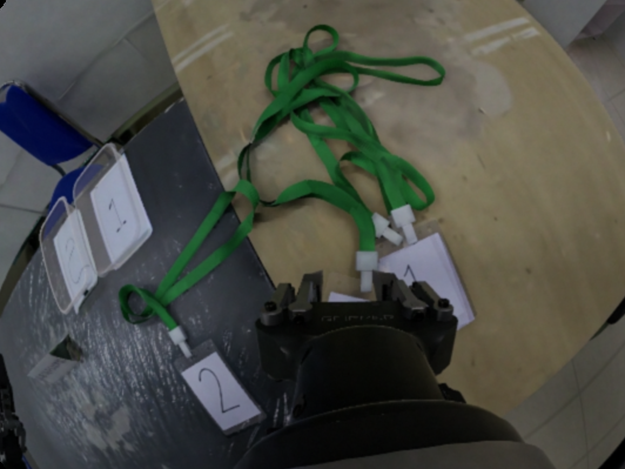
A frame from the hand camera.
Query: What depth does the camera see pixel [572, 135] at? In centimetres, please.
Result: 25.6 cm
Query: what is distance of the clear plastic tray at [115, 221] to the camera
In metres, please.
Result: 0.343 m
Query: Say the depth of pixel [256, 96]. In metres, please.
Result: 0.326 m
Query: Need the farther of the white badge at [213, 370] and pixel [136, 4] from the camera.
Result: Pixel [136, 4]
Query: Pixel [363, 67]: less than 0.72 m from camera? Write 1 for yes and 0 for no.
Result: 1
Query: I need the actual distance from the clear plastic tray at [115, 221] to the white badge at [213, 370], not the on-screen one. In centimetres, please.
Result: 25.3 cm
